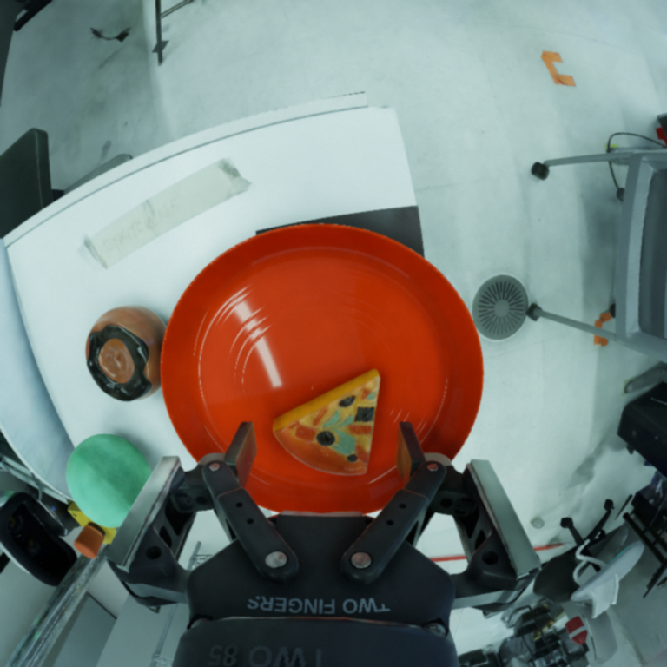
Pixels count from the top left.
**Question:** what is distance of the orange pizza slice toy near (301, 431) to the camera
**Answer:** approximately 177 millimeters

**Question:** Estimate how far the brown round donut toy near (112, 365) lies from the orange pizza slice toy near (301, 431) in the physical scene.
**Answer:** approximately 121 millimeters

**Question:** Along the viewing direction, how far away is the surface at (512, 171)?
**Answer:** approximately 878 millimeters

